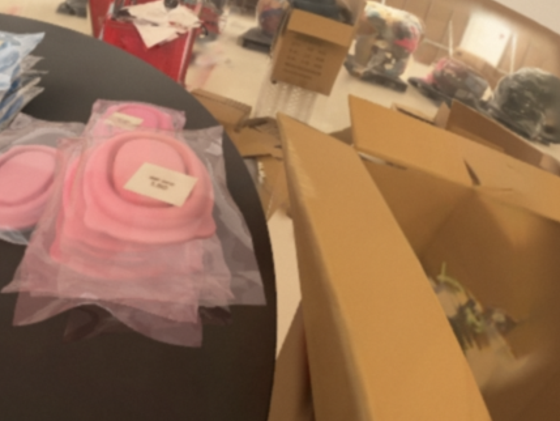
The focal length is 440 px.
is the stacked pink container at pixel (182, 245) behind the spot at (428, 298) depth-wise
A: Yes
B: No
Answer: B
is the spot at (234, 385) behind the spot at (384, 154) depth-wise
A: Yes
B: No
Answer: B
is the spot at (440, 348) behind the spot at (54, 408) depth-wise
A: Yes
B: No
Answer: A
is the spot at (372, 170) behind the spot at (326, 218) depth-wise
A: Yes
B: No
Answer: A
